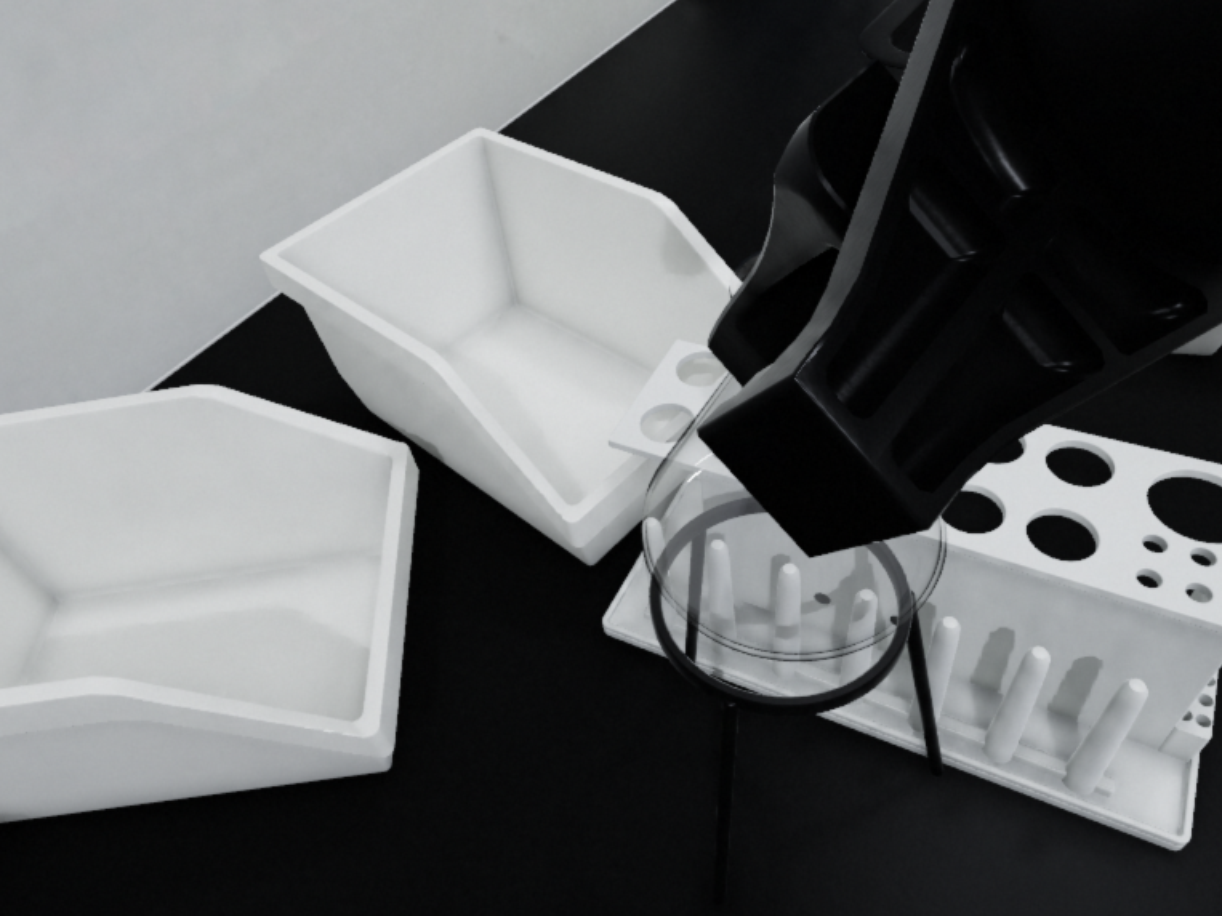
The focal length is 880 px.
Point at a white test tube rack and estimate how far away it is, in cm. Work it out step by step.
Location: (1091, 681)
Edges: (1051, 803), (1169, 451)
Size in pixels = √((1169 - 1051)² + (803 - 451)²) = 371 px
True size ≈ 13.7 cm
Depth = focal length · true size / size in pixels = 880 · 13.7 / 371 = 32.5 cm
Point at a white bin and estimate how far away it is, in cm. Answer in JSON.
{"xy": [178, 548], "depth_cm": 44.7}
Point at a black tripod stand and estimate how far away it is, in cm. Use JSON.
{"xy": [849, 695], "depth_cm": 24.7}
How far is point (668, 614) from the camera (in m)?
0.394
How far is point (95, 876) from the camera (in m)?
0.365
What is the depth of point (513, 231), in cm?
54.7
